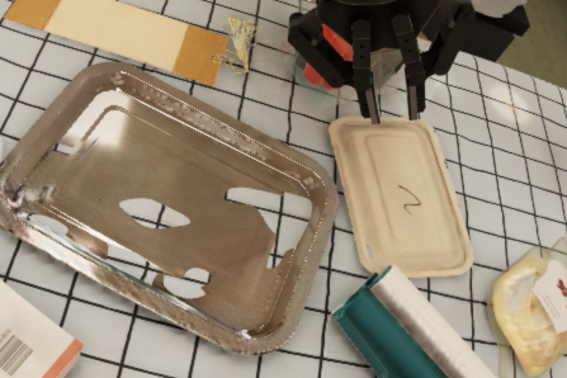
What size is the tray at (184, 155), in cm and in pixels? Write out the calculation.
True span ≈ 25.0 cm
Edges: (28, 129), (314, 277)
Apparent span = √((314 − 28)² + (277 − 129)²) = 322 px
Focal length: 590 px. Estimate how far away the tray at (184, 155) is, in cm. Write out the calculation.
Distance from the camera = focal length × true span ÷ apparent span = 590 × 25.0 ÷ 322 = 45.8 cm
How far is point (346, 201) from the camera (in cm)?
49.6
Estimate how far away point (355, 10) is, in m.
0.375
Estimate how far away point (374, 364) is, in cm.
39.8
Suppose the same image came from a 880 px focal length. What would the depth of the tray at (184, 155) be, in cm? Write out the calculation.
Distance from the camera = focal length × true span ÷ apparent span = 880 × 25.0 ÷ 322 = 68.3 cm
